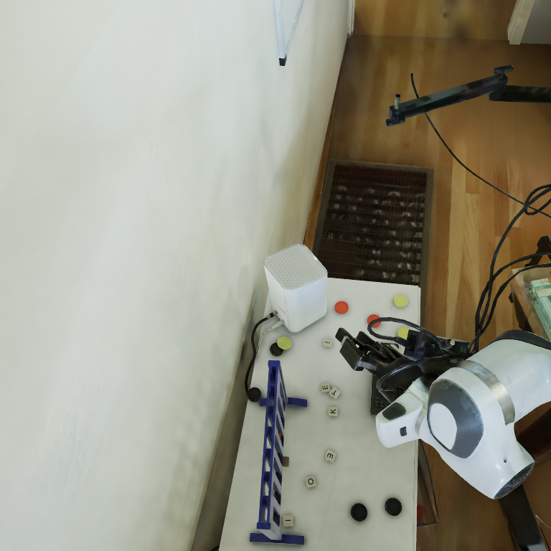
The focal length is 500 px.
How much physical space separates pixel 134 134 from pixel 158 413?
1.296ft

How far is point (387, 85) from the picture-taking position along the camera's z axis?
8.220 feet

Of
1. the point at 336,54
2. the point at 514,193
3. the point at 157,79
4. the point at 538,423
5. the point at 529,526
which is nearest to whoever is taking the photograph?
the point at 157,79

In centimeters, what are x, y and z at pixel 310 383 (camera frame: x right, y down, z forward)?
(7.6, 23.6, 109.5)

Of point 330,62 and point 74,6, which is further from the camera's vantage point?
point 330,62

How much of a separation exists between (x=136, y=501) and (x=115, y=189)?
431 millimetres

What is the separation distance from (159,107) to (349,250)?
1.483 meters

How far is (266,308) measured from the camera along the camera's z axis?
1199mm

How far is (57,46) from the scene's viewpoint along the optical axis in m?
0.401

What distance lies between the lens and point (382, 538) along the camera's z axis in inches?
36.62

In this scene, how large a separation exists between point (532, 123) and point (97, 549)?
7.893 ft

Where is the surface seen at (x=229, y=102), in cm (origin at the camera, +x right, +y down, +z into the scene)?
(-7.8, -29.4, 85.1)

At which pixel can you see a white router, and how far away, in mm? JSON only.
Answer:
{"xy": [293, 283], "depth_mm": 988}

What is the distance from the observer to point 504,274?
189.3cm

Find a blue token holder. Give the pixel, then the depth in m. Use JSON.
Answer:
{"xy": [275, 419], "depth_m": 0.817}

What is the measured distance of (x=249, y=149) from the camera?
102.2 centimetres

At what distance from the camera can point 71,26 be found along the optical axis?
0.414 metres

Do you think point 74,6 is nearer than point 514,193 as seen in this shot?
Yes

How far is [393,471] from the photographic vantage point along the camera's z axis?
3.242ft
